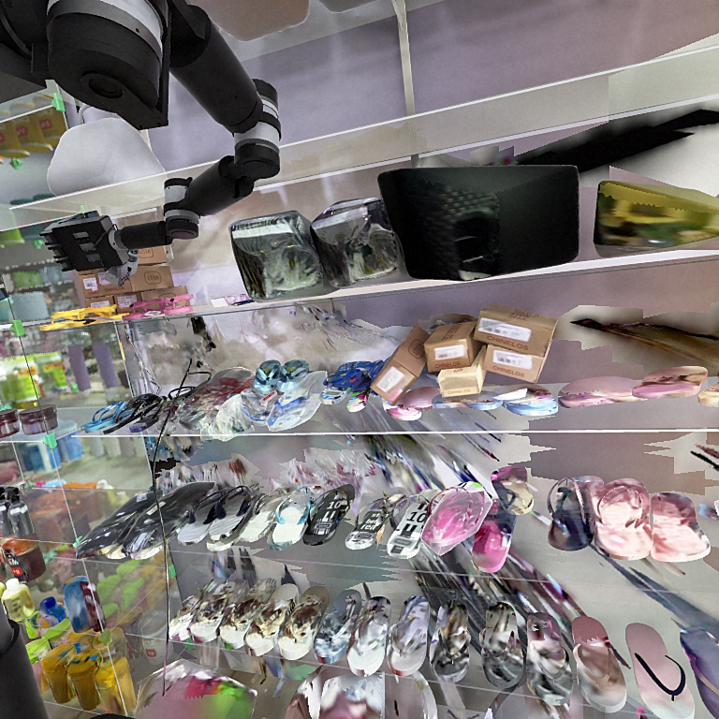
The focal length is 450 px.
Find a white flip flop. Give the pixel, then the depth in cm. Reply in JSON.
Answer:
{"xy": [292, 533], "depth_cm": 111.4}

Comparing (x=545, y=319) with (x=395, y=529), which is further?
(x=395, y=529)

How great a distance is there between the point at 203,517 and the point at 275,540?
0.305 metres

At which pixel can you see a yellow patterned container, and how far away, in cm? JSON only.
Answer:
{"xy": [667, 213], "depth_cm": 73.7}

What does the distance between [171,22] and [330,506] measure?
1064mm

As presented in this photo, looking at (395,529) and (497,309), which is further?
(395,529)

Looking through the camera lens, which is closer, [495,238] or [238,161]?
[238,161]

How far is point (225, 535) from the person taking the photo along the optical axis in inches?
44.70

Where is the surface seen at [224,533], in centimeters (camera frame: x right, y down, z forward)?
(-34.5, 44.3, 113.8)

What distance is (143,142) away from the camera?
1.145 meters

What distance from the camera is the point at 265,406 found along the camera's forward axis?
109.3cm

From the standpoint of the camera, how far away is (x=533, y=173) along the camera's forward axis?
840mm

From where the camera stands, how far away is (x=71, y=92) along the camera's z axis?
1.452 ft

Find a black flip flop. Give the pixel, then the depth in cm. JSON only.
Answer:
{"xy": [315, 535], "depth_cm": 110.0}

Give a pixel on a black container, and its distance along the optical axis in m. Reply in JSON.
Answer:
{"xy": [477, 219], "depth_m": 0.798}

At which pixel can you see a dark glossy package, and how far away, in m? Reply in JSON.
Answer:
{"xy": [291, 258], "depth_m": 0.963}

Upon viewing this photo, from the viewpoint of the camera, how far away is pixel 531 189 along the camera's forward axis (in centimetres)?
82.0

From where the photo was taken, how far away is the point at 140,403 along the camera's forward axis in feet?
4.105

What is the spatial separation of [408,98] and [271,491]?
1134mm

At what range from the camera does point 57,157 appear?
1.080 m

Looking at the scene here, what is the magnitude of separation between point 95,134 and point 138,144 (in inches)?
3.72

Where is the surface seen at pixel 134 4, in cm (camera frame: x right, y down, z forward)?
(-20.8, -32.8, 41.2)
